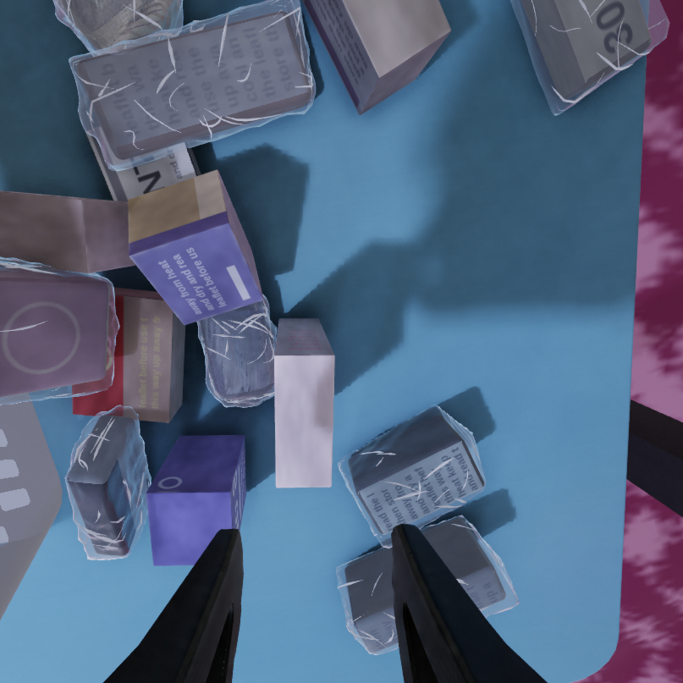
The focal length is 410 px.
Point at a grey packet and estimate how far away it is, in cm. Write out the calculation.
Location: (253, 52)
Edge pixels: (80, 118), (309, 49)
Size in pixels = √((309 - 80)² + (118 - 49)²) = 239 px
Actual size ≈ 8.8 cm
Depth = focal length × actual size / size in pixels = 410 × 8.8 / 239 = 15.1 cm
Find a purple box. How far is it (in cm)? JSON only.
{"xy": [179, 527], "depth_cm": 16.4}
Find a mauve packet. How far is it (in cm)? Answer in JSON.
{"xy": [32, 313], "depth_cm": 13.0}
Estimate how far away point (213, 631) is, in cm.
6.9
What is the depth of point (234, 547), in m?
0.087
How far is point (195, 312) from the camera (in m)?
0.167
